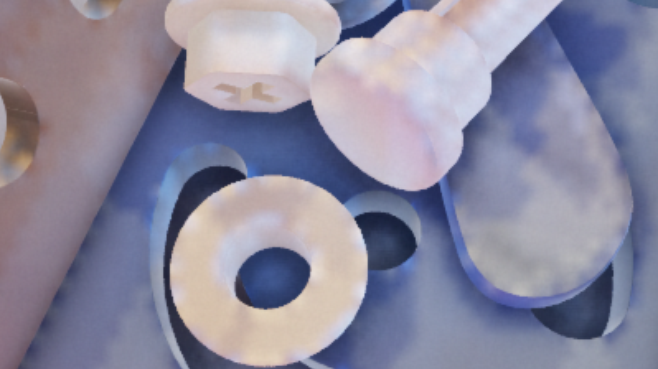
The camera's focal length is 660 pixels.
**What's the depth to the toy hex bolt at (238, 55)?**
The depth is 0.111 metres.

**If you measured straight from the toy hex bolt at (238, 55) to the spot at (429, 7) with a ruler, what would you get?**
Close to 0.043 metres.

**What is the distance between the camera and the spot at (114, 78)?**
Around 0.123 metres.

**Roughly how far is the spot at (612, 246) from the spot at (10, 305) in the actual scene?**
Close to 0.100 metres.

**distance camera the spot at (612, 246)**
Its depth is about 0.112 metres.

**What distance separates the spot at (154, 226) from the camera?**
The spot at (154, 226) sits about 0.126 metres away.

